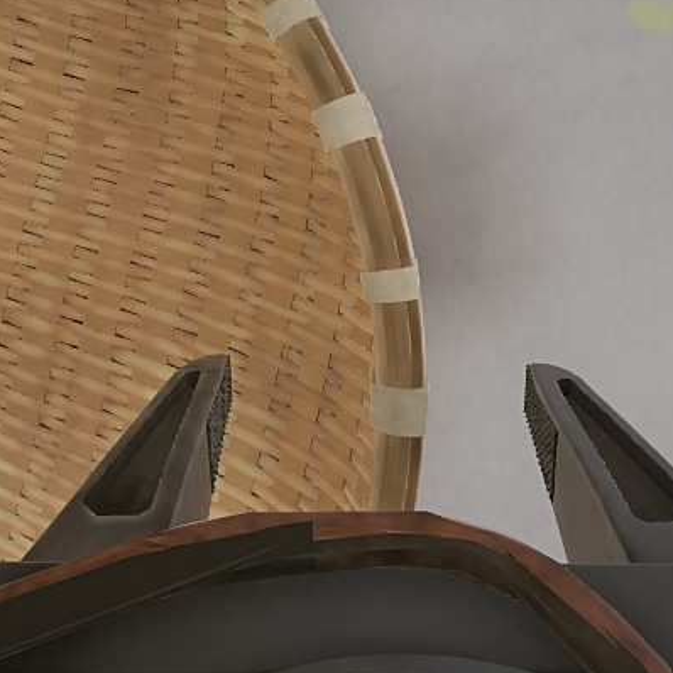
estimated depth of the surface at (2,173)	269 mm.
which farther the surface at (325,601) or the surface at (208,454)	The surface at (208,454).
the surface at (208,454) distance from the surface at (415,279)	51 mm.
viewer distance to the surface at (171,234)	262 mm.
